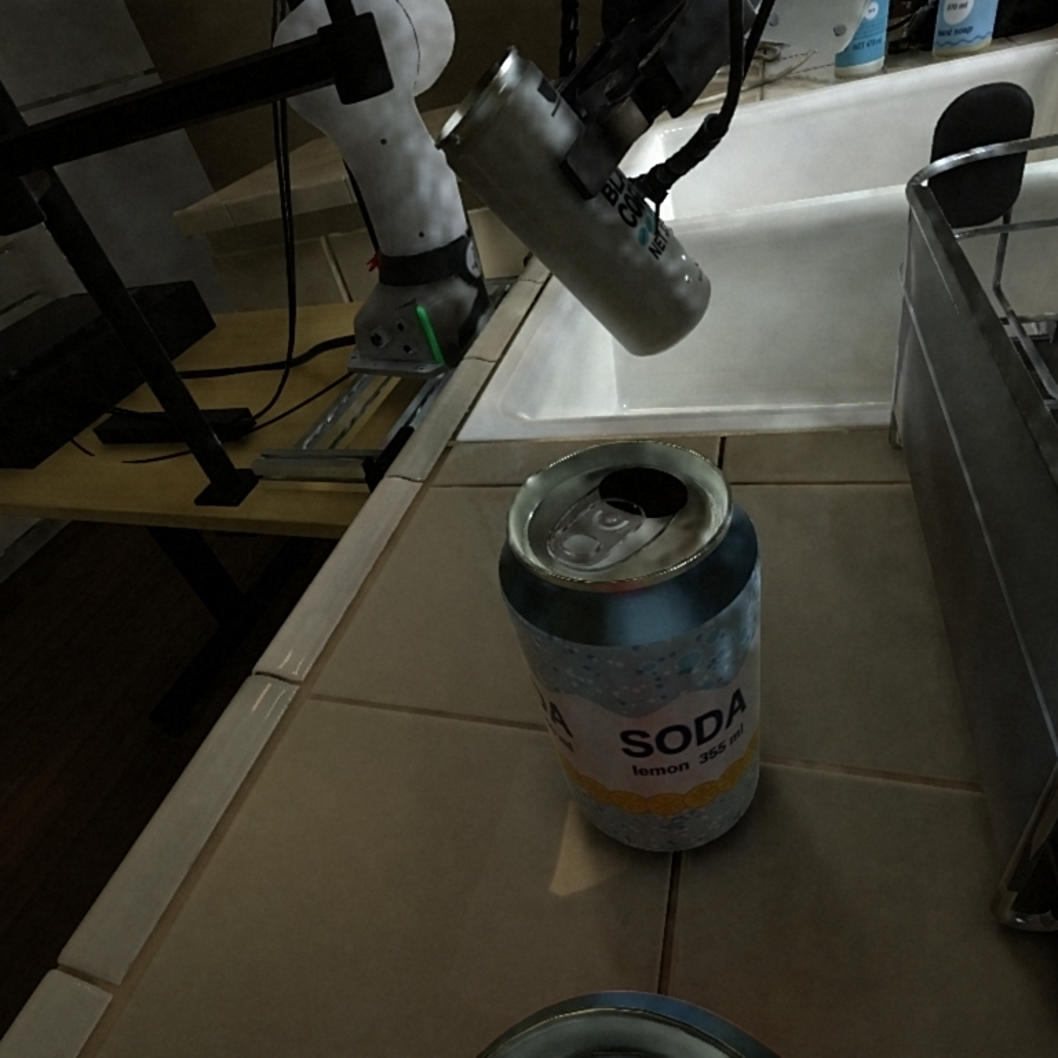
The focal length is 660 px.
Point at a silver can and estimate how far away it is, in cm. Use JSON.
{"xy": [630, 299], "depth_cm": 34.4}
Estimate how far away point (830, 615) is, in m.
0.268
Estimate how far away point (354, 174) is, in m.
0.736
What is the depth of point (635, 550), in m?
0.153
